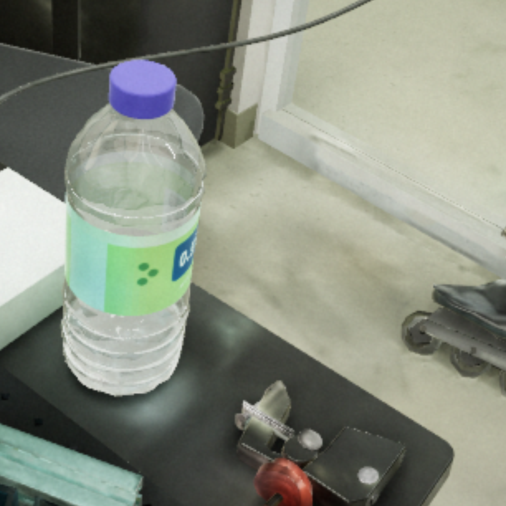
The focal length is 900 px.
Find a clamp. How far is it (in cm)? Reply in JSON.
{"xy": [367, 457], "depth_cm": 46.8}
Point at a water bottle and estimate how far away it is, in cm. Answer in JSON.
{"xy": [129, 301], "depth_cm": 44.7}
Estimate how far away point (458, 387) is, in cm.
160.9
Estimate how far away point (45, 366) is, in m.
0.518
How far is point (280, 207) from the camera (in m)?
1.962
